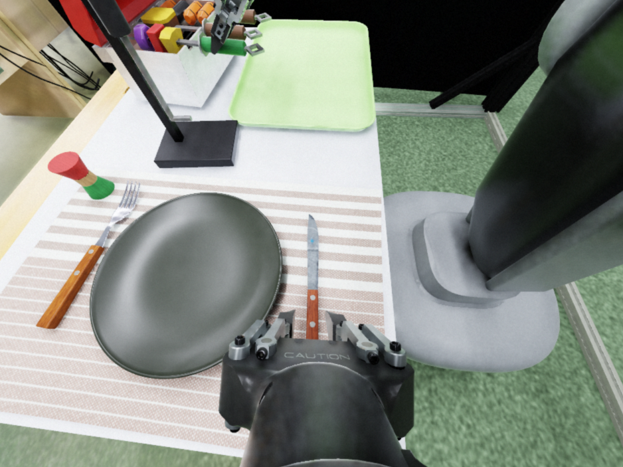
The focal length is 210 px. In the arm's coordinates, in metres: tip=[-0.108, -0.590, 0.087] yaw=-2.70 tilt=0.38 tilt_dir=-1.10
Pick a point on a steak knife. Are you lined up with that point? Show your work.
Steak knife: at (314, 292)
Spot straight below the gripper: (309, 314)
Error right in the picture ≈ 0.004 m
Error up in the picture ≈ 0.023 m
Picture right, in the arm's axes = (cos(yaw), sin(yaw)) = (cos(-2.70), sin(-2.70)) = (-0.904, -0.427)
Picture up, in the arm's axes = (-sin(yaw), cos(yaw)) = (0.427, -0.904)
Move = error right × picture right + error up × picture up = 0.004 × (-0.904, -0.427) + 0.023 × (0.427, -0.904) = (0.006, -0.023) m
New position = tip + move = (-0.108, -0.590) + (0.006, -0.023) = (-0.102, -0.613) m
Length of the move = √(0.006² + (-0.023)²) = 0.024 m
Lined up (within 0.02 m)? 0.024 ≥ 0.02, so no
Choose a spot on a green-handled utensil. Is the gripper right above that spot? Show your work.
Green-handled utensil: at (232, 48)
Spot straight below the gripper: (309, 314)
Error right in the picture ≈ -0.130 m
Error up in the picture ≈ 0.371 m
Picture right, in the arm's axes = (cos(yaw), sin(yaw)) = (cos(-2.70), sin(-2.70)) = (-0.904, -0.427)
Picture up, in the arm's axes = (-sin(yaw), cos(yaw)) = (0.427, -0.904)
Move = error right × picture right + error up × picture up = -0.130 × (-0.904, -0.427) + 0.371 × (0.427, -0.904) = (0.276, -0.280) m
New position = tip + move = (-0.108, -0.590) + (0.276, -0.280) = (0.168, -0.870) m
Length of the move = √(0.276² + (-0.280)²) = 0.393 m
Lined up (within 0.02 m)? 0.393 ≥ 0.02, so no
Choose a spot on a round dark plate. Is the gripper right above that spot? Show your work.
Round dark plate: at (147, 305)
Spot straight below the gripper: (309, 314)
Error right in the picture ≈ -0.183 m
Error up in the picture ≈ 0.002 m
Picture right, in the arm's axes = (cos(yaw), sin(yaw)) = (cos(-2.70), sin(-2.70)) = (-0.904, -0.427)
Picture up, in the arm's axes = (-sin(yaw), cos(yaw)) = (0.427, -0.904)
Move = error right × picture right + error up × picture up = -0.183 × (-0.904, -0.427) + 0.002 × (0.427, -0.904) = (0.166, 0.076) m
New position = tip + move = (-0.108, -0.590) + (0.166, 0.076) = (0.058, -0.514) m
Length of the move = √(0.166² + 0.076²) = 0.183 m
Lined up (within 0.02 m)? 0.183 ≥ 0.02, so no
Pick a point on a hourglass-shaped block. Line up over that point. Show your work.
Hourglass-shaped block: at (72, 164)
Spot straight below the gripper: (309, 314)
Error right in the picture ≈ -0.302 m
Error up in the picture ≈ 0.159 m
Picture right, in the arm's axes = (cos(yaw), sin(yaw)) = (cos(-2.70), sin(-2.70)) = (-0.904, -0.427)
Picture up, in the arm's axes = (-sin(yaw), cos(yaw)) = (0.427, -0.904)
Move = error right × picture right + error up × picture up = -0.302 × (-0.904, -0.427) + 0.159 × (0.427, -0.904) = (0.341, -0.015) m
New position = tip + move = (-0.108, -0.590) + (0.341, -0.015) = (0.233, -0.605) m
Length of the move = √(0.341² + (-0.015)²) = 0.341 m
Already lined up (within 0.02 m)? 0.341 ≥ 0.02, so no
